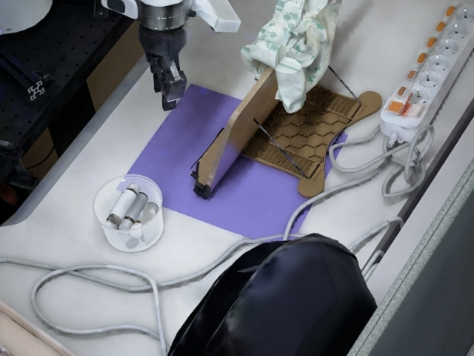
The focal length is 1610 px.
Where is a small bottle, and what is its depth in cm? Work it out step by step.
Pixel: (130, 193)
Edges: (112, 223), (133, 189)
Apparent span = √((133 − 112)² + (223 − 189)²) = 40 px
Real span ≈ 6.6 cm
Distance = focal length × real span ÷ apparent span = 1610 × 6.6 ÷ 40 = 265.6 cm
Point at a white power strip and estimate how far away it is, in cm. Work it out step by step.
Pixel: (418, 93)
Edges: (411, 63), (450, 88)
Apparent span = √((450 − 411)² + (88 − 63)²) = 46 px
Real span ≈ 8.0 cm
Distance = focal length × real span ÷ apparent span = 1610 × 8.0 ÷ 46 = 280.0 cm
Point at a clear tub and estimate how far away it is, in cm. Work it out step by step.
Pixel: (100, 205)
Edges: (125, 174), (129, 252)
Apparent span = √((129 − 125)² + (252 − 174)²) = 78 px
Real span ≈ 13.0 cm
Distance = focal length × real span ÷ apparent span = 1610 × 13.0 ÷ 78 = 268.3 cm
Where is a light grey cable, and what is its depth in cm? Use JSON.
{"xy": [412, 145], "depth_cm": 260.3}
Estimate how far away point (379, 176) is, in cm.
271.0
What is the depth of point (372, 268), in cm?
260.1
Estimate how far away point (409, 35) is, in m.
2.90
